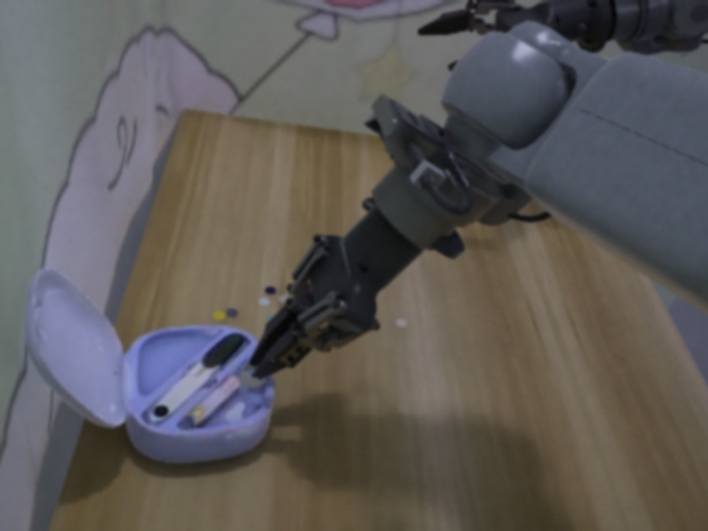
> Distance of the spot at pixel <53, 365> from the lens?
A. 534mm
B. 1122mm
A
> Identify the one closer to the camera: the spot at pixel <483, 258> or the spot at pixel <194, 294>.
A. the spot at pixel <194, 294>
B. the spot at pixel <483, 258>
A
> Which has the larger depth value, the spot at pixel <483, 528> or the spot at pixel <295, 244>?
A. the spot at pixel <295, 244>
B. the spot at pixel <483, 528>
A
> For the spot at pixel <700, 457> and the spot at pixel <509, 264>, which is farther from the camera?
A. the spot at pixel <700, 457>
B. the spot at pixel <509, 264>
B
